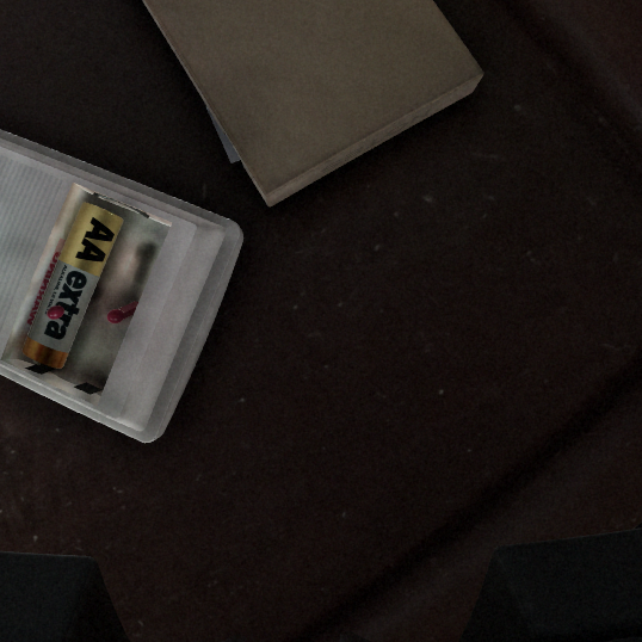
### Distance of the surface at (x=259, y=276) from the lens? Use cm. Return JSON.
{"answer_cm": 23.1}

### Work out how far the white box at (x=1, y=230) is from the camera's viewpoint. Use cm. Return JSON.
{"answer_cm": 19.0}

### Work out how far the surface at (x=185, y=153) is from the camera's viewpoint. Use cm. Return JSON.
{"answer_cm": 23.1}

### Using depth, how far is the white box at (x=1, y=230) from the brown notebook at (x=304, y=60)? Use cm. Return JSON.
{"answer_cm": 10.6}

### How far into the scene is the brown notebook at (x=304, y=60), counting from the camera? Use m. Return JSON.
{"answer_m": 0.211}

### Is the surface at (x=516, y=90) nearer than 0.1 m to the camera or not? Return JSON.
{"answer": false}

